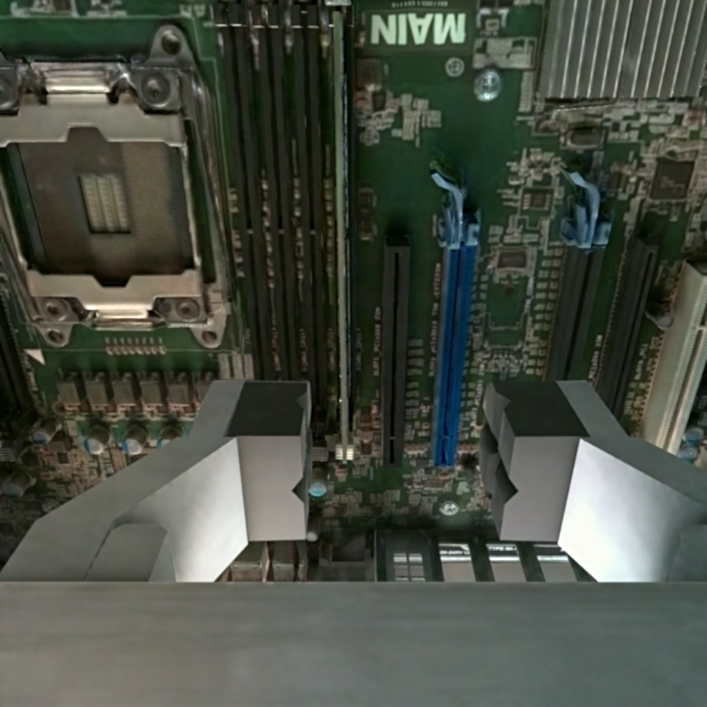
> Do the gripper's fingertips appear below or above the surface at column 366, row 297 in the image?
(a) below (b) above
(a) below
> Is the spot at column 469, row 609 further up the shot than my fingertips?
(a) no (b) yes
(a) no
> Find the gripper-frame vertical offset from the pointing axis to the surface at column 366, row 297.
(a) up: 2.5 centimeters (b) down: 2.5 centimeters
(b) down: 2.5 centimeters
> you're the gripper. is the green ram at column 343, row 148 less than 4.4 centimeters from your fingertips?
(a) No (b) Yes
(a) No
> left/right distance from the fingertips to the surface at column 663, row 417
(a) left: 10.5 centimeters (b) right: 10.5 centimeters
(b) right: 10.5 centimeters
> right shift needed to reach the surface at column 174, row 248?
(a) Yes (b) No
(b) No
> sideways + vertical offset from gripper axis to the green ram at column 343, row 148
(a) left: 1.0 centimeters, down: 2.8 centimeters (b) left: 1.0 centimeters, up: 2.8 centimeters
(b) left: 1.0 centimeters, up: 2.8 centimeters
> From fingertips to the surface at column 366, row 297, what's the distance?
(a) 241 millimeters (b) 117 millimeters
(b) 117 millimeters
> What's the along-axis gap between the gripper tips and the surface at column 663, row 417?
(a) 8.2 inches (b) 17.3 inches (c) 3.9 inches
(c) 3.9 inches
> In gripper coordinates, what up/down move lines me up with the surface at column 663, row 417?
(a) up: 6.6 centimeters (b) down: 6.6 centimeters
(b) down: 6.6 centimeters
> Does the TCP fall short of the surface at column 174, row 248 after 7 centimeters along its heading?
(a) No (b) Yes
(b) Yes
